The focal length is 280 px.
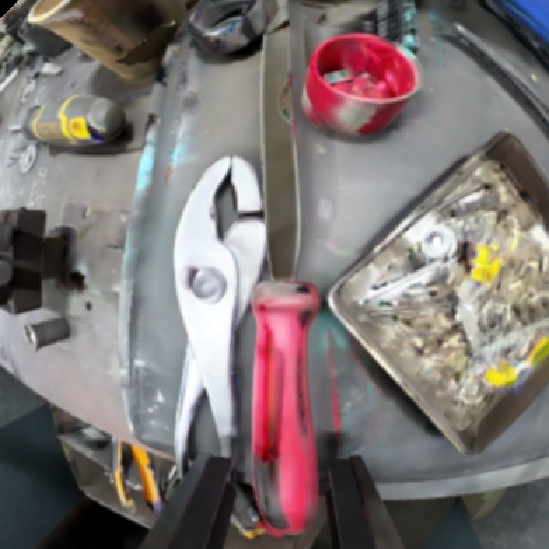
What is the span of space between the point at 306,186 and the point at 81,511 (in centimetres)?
58.3

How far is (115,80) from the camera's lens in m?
0.126

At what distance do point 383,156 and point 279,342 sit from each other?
0.277 feet

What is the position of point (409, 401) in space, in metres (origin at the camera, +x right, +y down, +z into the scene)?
(0.059, 0.055, 0.101)

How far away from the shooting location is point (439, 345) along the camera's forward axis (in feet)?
0.288

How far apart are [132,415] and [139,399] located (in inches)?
0.41

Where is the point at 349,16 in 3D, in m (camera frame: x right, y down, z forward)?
(0.037, -0.143, 0.100)

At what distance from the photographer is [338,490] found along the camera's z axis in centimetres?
6.3

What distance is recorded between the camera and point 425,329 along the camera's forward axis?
91 mm

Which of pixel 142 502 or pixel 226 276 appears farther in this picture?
pixel 142 502

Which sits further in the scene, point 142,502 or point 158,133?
point 142,502

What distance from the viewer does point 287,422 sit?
84 millimetres

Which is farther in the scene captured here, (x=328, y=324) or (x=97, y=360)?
(x=97, y=360)

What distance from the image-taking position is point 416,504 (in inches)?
40.76

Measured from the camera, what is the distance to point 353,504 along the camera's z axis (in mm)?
56

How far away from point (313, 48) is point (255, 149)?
65 mm

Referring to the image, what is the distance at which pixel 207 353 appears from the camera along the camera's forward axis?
10.3 centimetres
